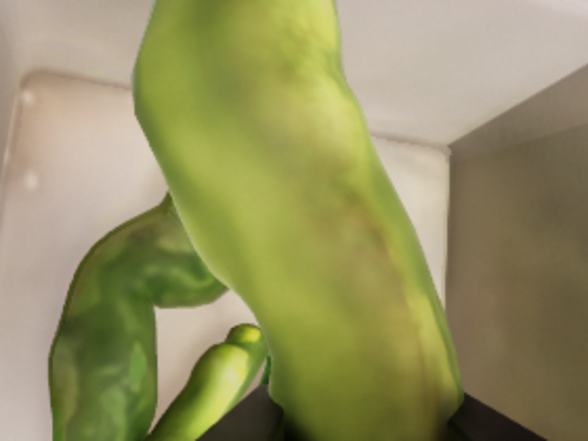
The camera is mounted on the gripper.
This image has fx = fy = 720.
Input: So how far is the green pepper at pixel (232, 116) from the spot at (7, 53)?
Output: About 20.9 centimeters apart.
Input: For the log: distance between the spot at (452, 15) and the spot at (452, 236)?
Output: I'd say 13.3 centimeters.
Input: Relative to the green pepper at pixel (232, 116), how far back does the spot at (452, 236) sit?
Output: 26.5 centimeters behind.
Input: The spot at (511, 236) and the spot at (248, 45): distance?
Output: About 24.6 centimeters.
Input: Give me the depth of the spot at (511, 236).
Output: Depth: 31.7 centimeters.
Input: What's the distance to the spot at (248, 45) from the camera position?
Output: About 9.5 centimeters from the camera.
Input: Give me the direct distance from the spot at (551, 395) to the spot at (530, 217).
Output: Straight line: 7.4 centimeters.
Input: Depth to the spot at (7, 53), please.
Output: Approximately 27.0 centimeters.
